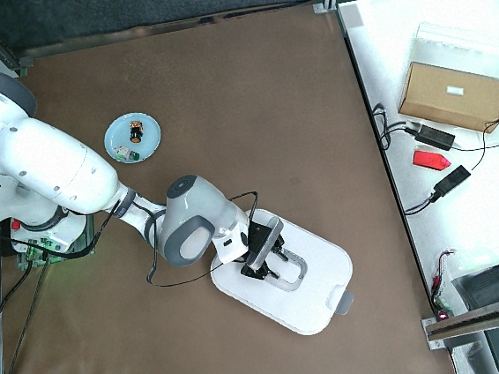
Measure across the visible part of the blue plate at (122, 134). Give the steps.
Physical span: about 18.0 cm
Edges: (105, 138), (160, 138)
Apparent span = 160 - 105 = 55 px
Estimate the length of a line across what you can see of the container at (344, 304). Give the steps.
Physical span: about 6.1 cm
Edges: (340, 313), (350, 292)
Apparent span = sqrt((350 - 340)^2 + (313 - 292)^2) = 23 px
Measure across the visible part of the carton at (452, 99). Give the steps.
Physical span: about 17.5 cm
Edges: (447, 124), (459, 70)
Apparent span = sqrt((459 - 447)^2 + (124 - 70)^2) = 55 px
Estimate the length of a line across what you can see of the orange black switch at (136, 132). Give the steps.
Physical span: about 7.2 cm
Edges: (136, 121), (136, 142)
Apparent span = 142 - 121 = 21 px
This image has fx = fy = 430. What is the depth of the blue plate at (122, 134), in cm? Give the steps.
Distance = focal length * physical span / apparent span = 430 * 18.0 / 55 = 140.7 cm
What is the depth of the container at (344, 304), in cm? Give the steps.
Distance = focal length * physical span / apparent span = 430 * 6.1 / 23 = 114.0 cm
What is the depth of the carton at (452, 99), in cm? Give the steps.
Distance = focal length * physical span / apparent span = 430 * 17.5 / 55 = 136.8 cm
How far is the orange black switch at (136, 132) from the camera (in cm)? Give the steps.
Distance = focal length * physical span / apparent span = 430 * 7.2 / 21 = 147.4 cm
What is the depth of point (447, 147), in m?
1.355
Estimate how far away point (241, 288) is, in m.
1.077
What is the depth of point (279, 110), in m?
1.435
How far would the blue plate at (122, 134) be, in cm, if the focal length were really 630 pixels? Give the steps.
Distance = focal length * physical span / apparent span = 630 * 18.0 / 55 = 206.2 cm
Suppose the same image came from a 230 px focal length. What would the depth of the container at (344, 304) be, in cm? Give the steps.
Distance = focal length * physical span / apparent span = 230 * 6.1 / 23 = 61.0 cm
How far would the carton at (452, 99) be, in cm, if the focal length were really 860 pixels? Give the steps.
Distance = focal length * physical span / apparent span = 860 * 17.5 / 55 = 273.6 cm
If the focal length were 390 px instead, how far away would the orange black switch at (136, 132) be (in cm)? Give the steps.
Distance = focal length * physical span / apparent span = 390 * 7.2 / 21 = 133.7 cm
